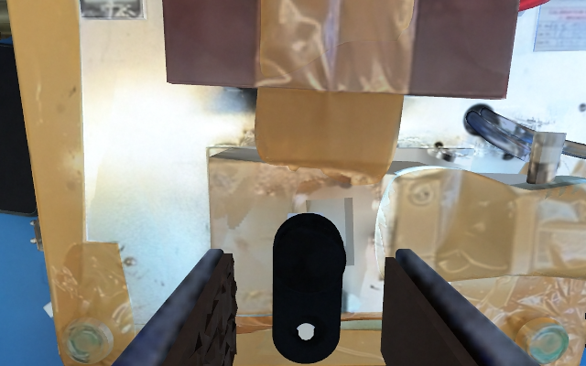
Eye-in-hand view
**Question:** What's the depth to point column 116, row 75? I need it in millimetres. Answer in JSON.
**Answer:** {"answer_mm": 174}

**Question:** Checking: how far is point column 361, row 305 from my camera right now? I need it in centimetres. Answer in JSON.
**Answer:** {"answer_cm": 13.1}

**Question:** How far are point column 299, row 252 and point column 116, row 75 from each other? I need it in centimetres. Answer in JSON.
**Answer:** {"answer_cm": 14.8}

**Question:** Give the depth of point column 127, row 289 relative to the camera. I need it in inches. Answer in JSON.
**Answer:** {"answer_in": 7.7}

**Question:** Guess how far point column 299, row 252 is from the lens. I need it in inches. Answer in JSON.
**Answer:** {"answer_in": 3.7}

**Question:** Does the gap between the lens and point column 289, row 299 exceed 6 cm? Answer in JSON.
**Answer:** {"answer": true}

